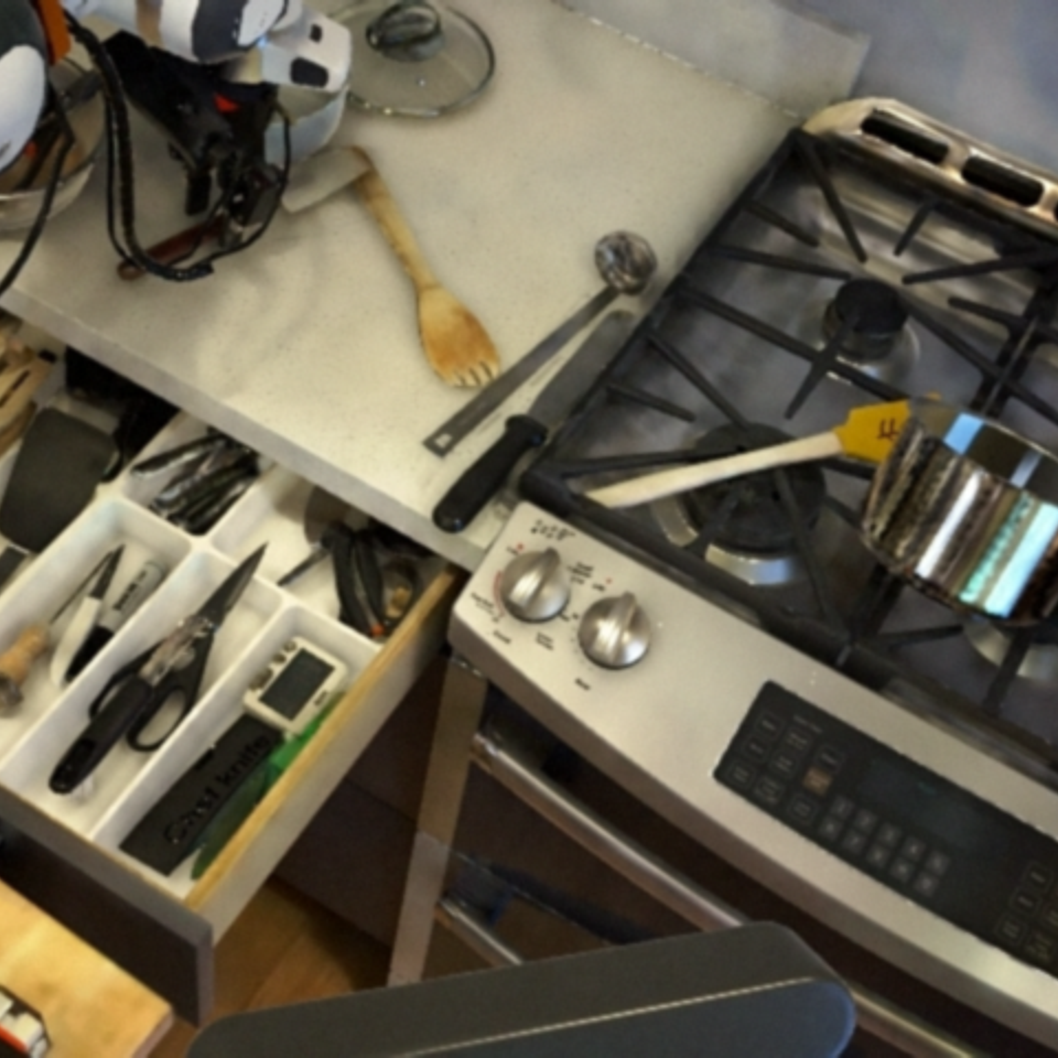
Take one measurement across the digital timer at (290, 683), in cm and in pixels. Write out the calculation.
Actual span ≈ 5.8 cm
Edge pixels: (269, 665), (321, 710)
Apparent span = √((321 - 269)² + (710 - 665)²) = 69 px
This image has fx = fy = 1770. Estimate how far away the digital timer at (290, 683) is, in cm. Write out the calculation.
Depth = focal length × actual span / apparent span = 1770 × 5.8 / 69 = 148.8 cm
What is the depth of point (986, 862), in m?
1.24
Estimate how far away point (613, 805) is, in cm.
144.0
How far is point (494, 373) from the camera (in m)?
1.47
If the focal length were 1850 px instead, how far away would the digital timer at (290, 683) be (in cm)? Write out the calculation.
Depth = focal length × actual span / apparent span = 1850 × 5.8 / 69 = 155.5 cm
